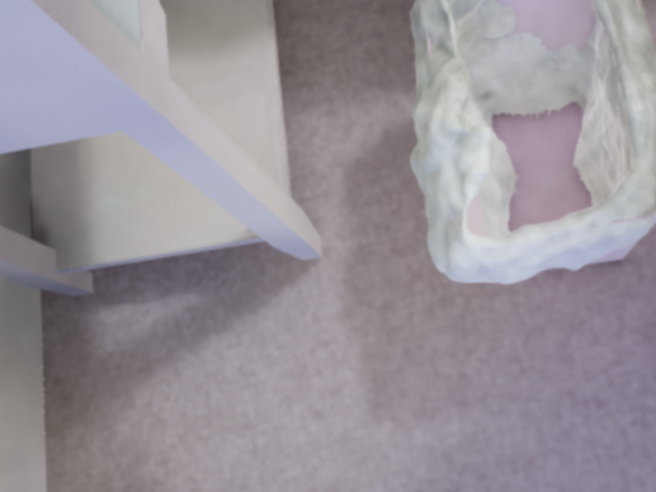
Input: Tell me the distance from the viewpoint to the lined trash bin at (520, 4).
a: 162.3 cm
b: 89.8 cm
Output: b
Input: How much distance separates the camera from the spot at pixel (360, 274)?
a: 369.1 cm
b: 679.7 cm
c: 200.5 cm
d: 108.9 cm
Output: d
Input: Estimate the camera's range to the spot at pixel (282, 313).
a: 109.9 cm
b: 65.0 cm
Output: a
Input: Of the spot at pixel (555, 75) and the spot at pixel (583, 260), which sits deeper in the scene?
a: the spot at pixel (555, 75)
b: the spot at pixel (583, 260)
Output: a
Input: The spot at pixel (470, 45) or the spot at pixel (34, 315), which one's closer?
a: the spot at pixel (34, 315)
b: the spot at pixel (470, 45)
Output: b
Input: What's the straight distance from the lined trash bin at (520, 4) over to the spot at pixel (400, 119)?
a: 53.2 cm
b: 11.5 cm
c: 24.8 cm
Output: c
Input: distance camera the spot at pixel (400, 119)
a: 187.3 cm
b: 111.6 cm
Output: b
